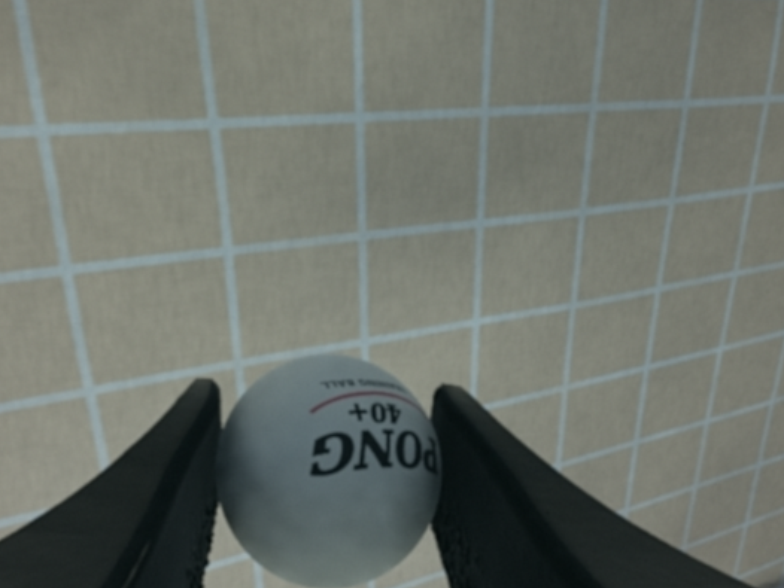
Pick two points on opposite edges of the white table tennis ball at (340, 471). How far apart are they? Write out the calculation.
Actual span ≈ 3.7 cm
Edge pixels: (216, 471), (441, 471)
Span in pixels = 441 - 216 = 225 px
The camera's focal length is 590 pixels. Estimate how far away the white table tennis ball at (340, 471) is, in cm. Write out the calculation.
Distance from the camera = focal length · actual span / span in pixels = 590 · 3.7 / 225 = 9.7 cm
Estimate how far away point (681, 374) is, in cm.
28.6
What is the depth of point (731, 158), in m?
0.258
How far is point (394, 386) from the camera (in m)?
0.100
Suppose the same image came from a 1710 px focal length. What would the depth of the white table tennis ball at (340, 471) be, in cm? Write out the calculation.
Distance from the camera = focal length · actual span / span in pixels = 1710 · 3.7 / 225 = 28.1 cm
